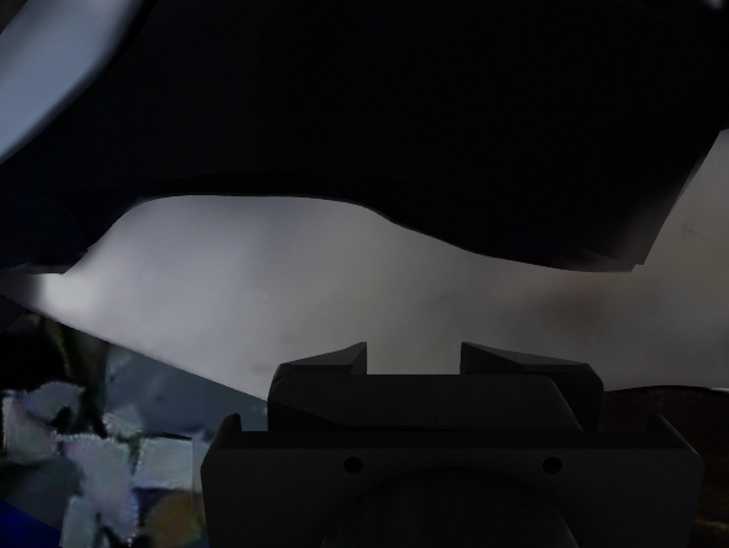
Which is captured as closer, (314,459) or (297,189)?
(314,459)

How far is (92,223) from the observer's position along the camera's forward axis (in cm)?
29.5

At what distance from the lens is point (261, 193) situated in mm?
288

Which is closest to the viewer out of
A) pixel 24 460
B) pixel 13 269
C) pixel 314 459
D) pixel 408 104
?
pixel 314 459

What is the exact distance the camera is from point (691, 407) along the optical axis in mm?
290

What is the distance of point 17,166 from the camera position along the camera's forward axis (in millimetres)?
284

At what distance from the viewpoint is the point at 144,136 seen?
27.8 centimetres

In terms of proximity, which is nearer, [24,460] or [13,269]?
[13,269]

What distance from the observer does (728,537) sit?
28.6 centimetres

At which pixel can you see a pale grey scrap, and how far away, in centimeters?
(35, 446), 99.1 centimeters

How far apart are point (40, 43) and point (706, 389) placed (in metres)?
0.37

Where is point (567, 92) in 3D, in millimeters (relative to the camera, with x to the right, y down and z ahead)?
(99, -88, 263)

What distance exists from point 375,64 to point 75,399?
0.98 meters

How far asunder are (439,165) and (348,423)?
0.594ft

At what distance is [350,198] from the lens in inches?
11.26

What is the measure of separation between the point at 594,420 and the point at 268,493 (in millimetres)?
83

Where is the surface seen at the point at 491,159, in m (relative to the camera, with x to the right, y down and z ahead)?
(0.064, -0.057, 0.272)

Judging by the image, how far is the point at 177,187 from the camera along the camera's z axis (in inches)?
11.39
